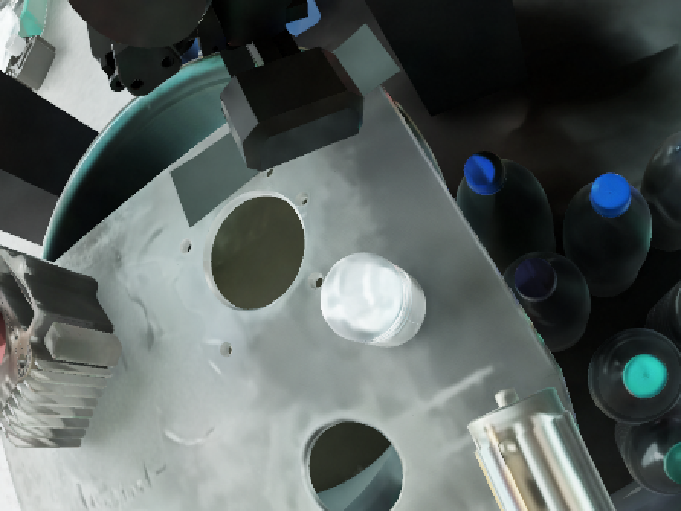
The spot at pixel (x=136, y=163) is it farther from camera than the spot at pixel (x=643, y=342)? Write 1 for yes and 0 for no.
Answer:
1
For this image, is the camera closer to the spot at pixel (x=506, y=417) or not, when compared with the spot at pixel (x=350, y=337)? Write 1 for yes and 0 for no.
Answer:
1
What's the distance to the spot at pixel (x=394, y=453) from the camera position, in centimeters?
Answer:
38.7 centimeters.
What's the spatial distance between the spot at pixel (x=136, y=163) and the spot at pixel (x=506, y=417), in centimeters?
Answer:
53.2 centimeters.
